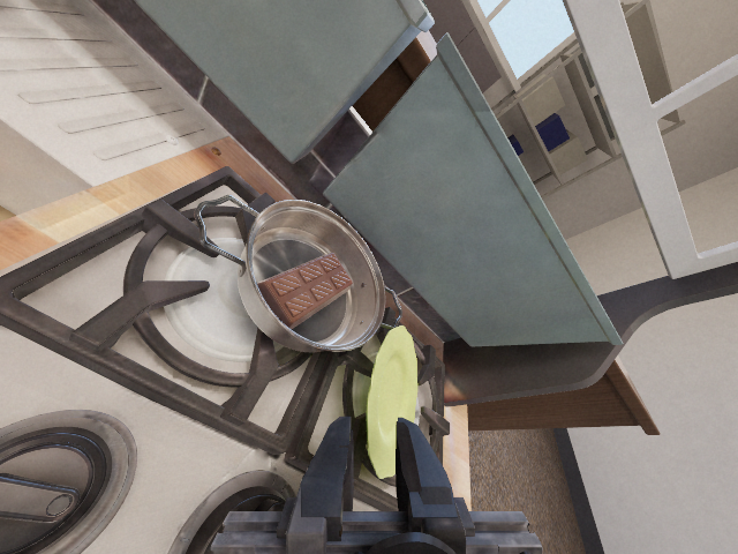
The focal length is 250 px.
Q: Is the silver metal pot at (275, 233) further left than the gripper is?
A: yes
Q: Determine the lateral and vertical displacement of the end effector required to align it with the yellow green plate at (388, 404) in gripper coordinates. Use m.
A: Go 0.011 metres to the right and 0.015 metres down.
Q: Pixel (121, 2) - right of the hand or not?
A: no
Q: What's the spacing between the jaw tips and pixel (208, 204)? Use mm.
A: That's about 138 millimetres.
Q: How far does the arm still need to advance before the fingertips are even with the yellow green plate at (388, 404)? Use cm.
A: I'd say 5.0 centimetres.
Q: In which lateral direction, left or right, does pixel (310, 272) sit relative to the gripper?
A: Left.
